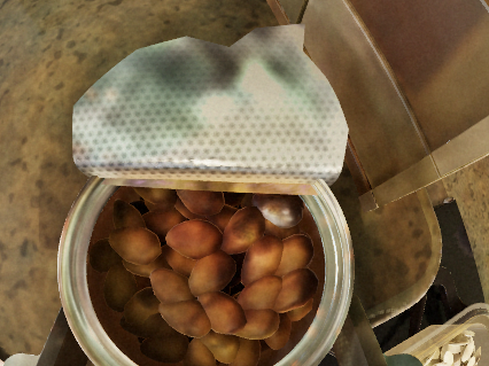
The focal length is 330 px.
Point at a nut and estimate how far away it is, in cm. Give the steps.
Position in the image: (185, 241)
Edges: (164, 303), (205, 216)
Size in the image = √((205 − 164)² + (303 − 216)²) = 96 px
Actual size ≈ 3.1 cm
Depth = focal length × actual size ÷ size in the image = 330 × 3.1 ÷ 96 = 10.7 cm
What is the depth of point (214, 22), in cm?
18.3
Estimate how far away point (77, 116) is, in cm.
8.7
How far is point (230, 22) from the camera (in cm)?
18.3
